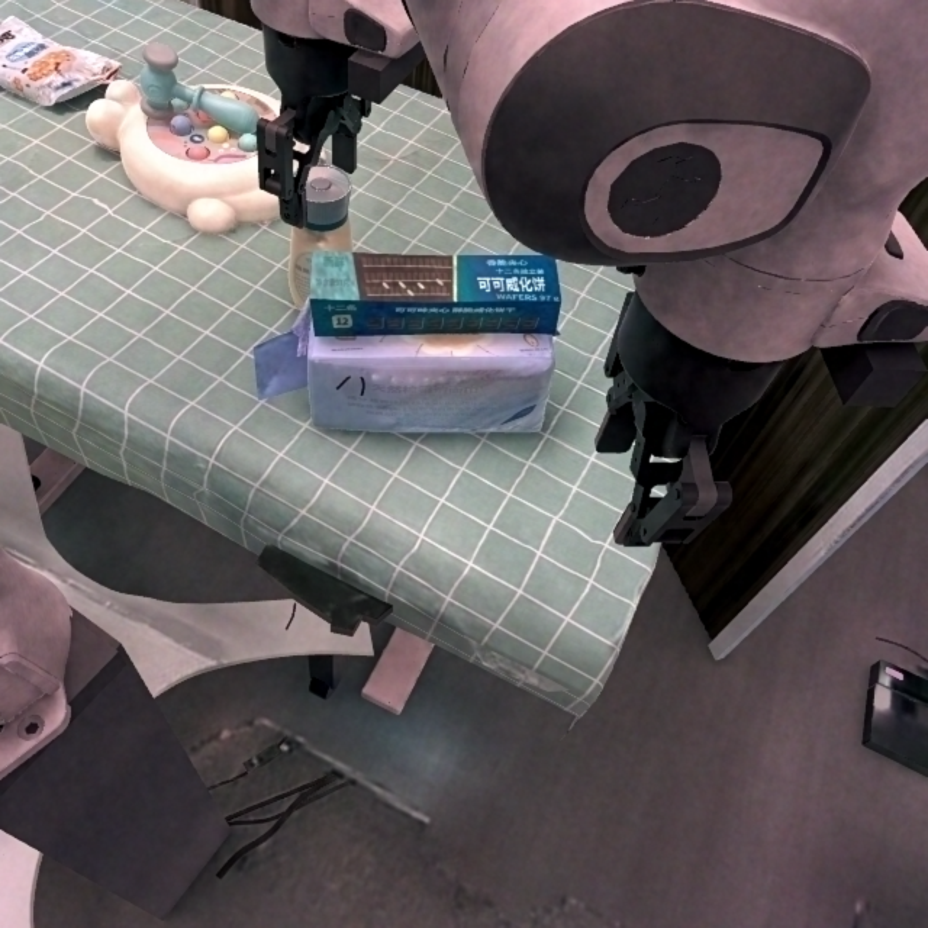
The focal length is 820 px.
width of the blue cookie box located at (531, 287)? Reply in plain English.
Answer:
I'd put it at 6.3 cm.
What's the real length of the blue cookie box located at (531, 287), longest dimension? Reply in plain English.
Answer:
It's about 20.2 cm long.
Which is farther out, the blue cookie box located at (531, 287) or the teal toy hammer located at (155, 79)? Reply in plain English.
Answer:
The teal toy hammer, by depth.
